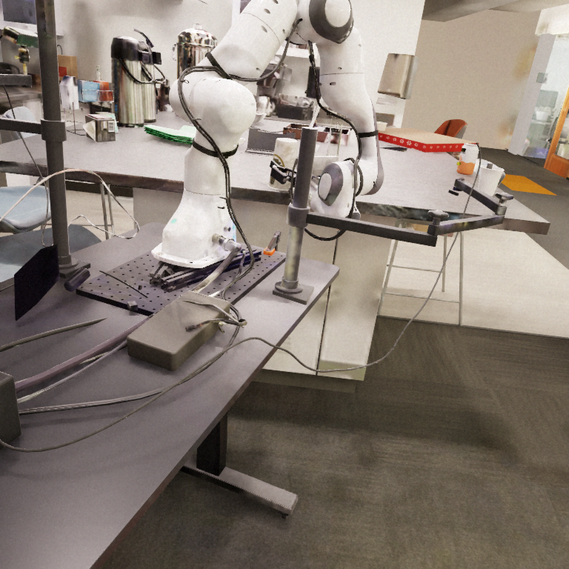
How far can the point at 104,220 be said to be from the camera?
3.067 metres

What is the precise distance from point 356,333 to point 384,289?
91.6 cm

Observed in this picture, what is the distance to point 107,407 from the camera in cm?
73.7

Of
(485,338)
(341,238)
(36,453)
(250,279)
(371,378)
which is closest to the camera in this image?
(36,453)

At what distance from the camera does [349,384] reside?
225.7cm

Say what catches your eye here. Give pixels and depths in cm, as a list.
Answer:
- air pot (127,76): 224.7 cm
- flat rectangular box (456,144): 268.4 cm

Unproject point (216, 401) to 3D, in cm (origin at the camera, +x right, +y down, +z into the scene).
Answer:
(-10.5, 18.0, 77.7)

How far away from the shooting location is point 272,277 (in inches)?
48.51

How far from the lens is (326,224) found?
3.502 feet

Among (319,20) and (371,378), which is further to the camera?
(371,378)

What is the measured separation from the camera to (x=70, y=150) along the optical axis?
5.817 ft

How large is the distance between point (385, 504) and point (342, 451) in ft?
0.876

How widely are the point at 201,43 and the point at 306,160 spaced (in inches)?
77.47

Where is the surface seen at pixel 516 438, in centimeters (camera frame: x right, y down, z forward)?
(96.9, 64.4, 210.4)

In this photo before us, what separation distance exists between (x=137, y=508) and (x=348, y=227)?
678 millimetres

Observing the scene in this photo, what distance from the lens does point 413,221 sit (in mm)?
2773

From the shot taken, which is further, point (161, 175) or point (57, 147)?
point (161, 175)

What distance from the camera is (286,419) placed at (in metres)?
2.063
